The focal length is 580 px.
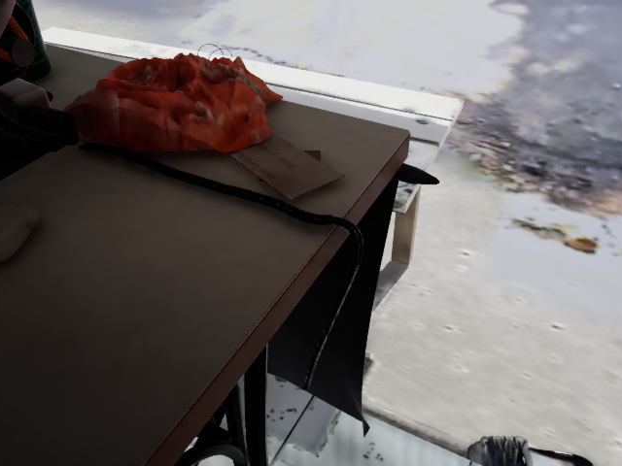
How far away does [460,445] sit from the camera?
3.735 ft

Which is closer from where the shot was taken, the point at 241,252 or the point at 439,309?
the point at 241,252

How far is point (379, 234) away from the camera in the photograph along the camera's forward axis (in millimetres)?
443

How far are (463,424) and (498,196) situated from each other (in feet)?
2.75

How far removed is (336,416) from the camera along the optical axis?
3.500ft

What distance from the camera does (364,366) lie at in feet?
4.22

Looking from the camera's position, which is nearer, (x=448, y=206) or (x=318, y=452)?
(x=318, y=452)

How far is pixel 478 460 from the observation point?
3.593 feet

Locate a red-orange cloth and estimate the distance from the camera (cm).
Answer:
[185, 86], 37.0 cm

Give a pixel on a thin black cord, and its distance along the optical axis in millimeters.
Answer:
[347, 226], 297 millimeters

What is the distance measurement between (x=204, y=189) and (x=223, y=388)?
5.08 inches

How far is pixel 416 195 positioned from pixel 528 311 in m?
0.39

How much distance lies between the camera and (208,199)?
32.1 cm

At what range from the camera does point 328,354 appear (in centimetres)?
59.5

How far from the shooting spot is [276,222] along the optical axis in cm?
30.4

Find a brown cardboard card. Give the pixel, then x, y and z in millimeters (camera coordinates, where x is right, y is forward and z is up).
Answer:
(305, 178), at (-3, 331, 31)

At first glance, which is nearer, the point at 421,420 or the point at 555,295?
the point at 421,420

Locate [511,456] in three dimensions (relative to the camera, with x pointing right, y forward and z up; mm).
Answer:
(366, 1065, -409)

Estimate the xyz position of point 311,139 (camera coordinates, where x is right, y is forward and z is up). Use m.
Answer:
(0.000, 0.372, 0.060)

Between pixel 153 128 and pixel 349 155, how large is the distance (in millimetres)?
118
